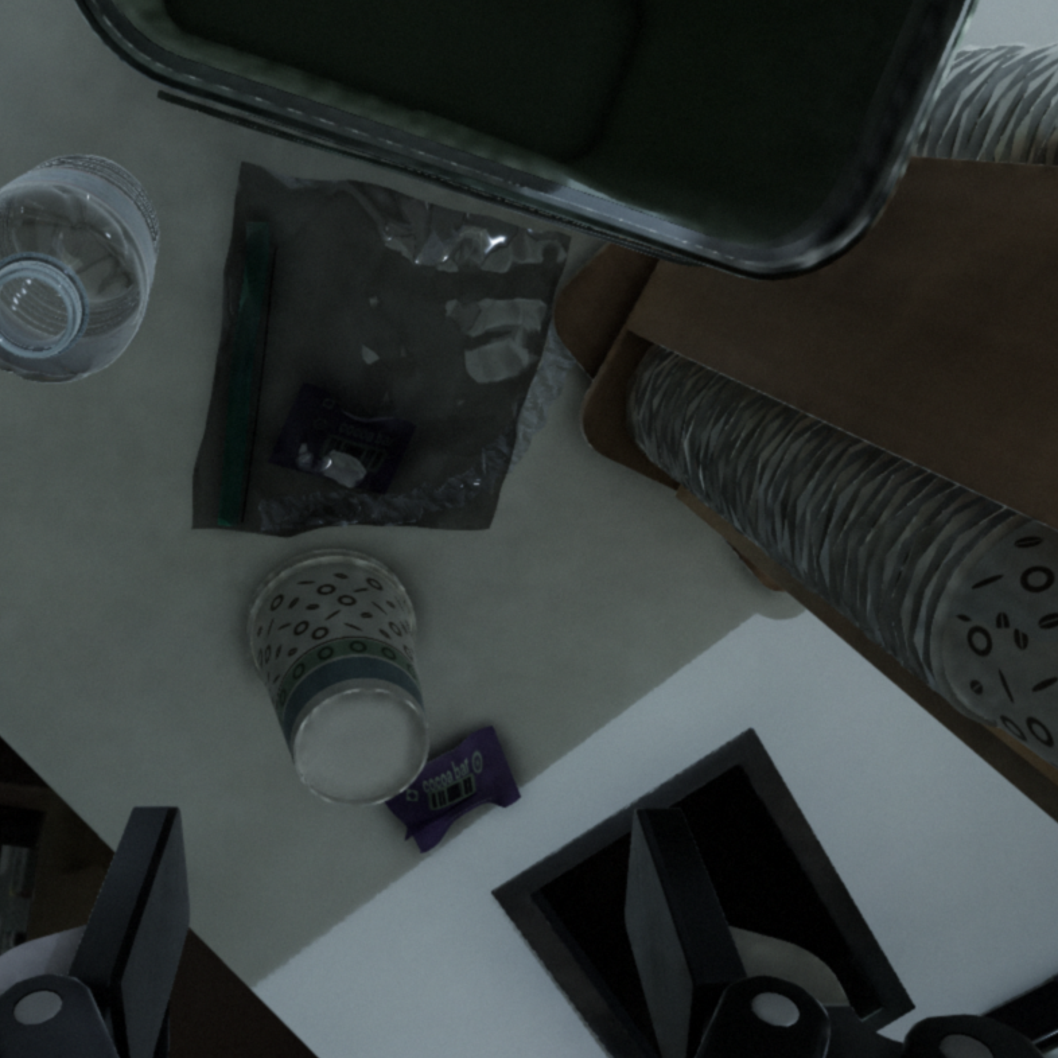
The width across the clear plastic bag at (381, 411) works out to 171 mm.
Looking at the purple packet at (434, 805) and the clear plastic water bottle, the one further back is the purple packet.
